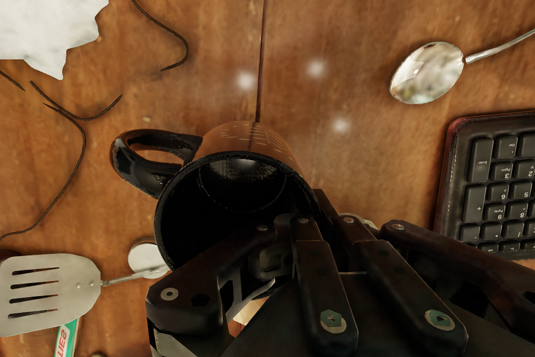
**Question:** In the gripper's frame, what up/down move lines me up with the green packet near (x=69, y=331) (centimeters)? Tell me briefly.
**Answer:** It's 19 cm down.

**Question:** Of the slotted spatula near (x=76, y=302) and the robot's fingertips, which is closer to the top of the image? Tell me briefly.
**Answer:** The robot's fingertips are closer to the top edge than the slotted spatula near (x=76, y=302).

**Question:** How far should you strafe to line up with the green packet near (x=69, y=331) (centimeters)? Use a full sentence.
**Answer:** The left-right offset of the green packet with respect to the end effector is 23 cm to the left.

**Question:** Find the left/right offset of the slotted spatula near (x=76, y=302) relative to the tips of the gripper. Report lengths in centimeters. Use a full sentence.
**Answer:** The horizontal offset in the image from the tool tip to the slotted spatula near (x=76, y=302) is 20 cm to the left.

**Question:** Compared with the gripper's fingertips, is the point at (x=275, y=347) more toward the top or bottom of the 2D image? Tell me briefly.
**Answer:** The point at (x=275, y=347) is nearer the bottom of the 2D image than the gripper's fingertips.

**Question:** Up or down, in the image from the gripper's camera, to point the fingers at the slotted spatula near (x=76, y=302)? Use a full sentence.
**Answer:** As shown by the wrist cam, the gripper reaches the slotted spatula near (x=76, y=302) in aim by moving down.

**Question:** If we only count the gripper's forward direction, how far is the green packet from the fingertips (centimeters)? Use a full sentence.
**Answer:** The fingertips would come level with the green packet after a forward move of 8 cm.

